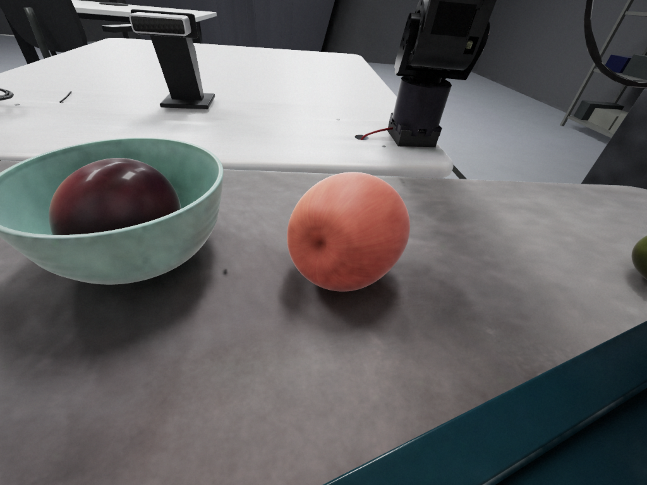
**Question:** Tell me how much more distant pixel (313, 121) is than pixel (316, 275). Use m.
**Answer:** 0.274m.

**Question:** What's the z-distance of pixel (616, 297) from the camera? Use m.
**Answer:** 0.216m.

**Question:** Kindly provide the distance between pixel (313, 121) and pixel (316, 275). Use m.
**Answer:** 0.336m.

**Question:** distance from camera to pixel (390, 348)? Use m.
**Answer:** 0.170m.

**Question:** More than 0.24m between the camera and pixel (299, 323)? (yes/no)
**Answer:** No.

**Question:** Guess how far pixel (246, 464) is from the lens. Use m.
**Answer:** 0.124m.

